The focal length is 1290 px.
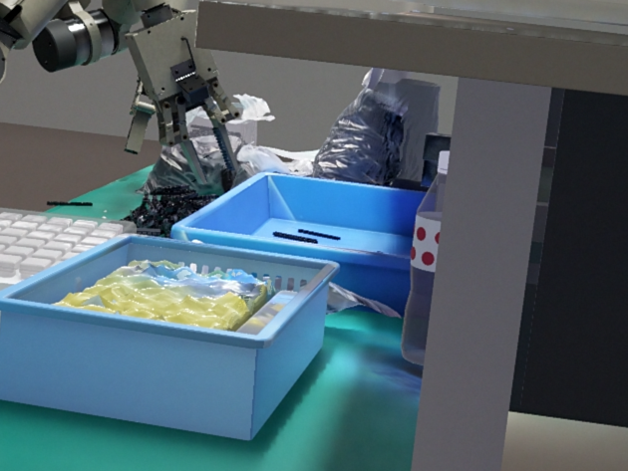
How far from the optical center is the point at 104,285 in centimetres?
119.9

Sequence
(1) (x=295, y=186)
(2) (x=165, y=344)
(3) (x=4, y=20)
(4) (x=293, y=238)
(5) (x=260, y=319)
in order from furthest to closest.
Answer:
(1) (x=295, y=186)
(4) (x=293, y=238)
(3) (x=4, y=20)
(5) (x=260, y=319)
(2) (x=165, y=344)

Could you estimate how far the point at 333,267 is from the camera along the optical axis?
1.27 metres

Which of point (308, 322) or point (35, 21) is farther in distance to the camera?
point (35, 21)

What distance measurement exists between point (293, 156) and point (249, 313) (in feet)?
3.16

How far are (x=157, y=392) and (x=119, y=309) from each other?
13.1cm

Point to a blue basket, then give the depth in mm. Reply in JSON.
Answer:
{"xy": [63, 353], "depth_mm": 1015}

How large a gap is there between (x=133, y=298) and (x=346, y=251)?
1.109 ft

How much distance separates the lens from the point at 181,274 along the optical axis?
1257 millimetres

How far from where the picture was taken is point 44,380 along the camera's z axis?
40.20 inches

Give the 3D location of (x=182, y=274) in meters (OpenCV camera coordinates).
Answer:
(-0.128, 0.038, 1.257)

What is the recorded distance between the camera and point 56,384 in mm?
1020

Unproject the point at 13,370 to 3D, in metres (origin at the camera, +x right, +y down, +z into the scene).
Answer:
(-0.239, 0.108, 1.025)

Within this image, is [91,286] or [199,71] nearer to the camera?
[91,286]

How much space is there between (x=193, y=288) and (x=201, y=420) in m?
0.23

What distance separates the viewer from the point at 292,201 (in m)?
1.96

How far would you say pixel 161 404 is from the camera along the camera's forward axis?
3.299ft

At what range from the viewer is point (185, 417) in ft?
3.29
